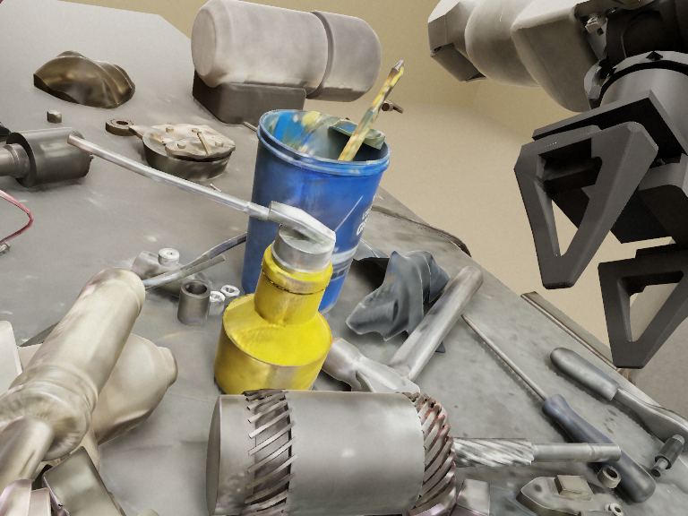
**How far does the camera sit from the yellow oil can @ [255, 329]?
1: 77 cm
2: 9 cm
3: 19 cm
4: 38 cm**
4

**The large gray armature @ [366, 468] and the surface at [210, 219]: how much farther off is the second one?
1: 46 cm
2: 21 cm
3: 68 cm
4: 31 cm**
4

**Is it more than 80 cm from the camera to the steel ratchet @ [672, 435]?
1: Yes
2: No**
2

**Taking depth into account, what's the distance between the yellow oil can @ [255, 329] and the steel hammer @ [436, 325]?
1: 80 cm
2: 18 cm
3: 9 cm
4: 39 cm**
2

**What depth does the camera see the steel hammer @ [436, 325] at?
1: 78 cm
2: 50 cm**
2

**Verify: the surface at [394, 314] has smaller depth from the camera than the surface at [585, 152].
1: No
2: Yes**
1

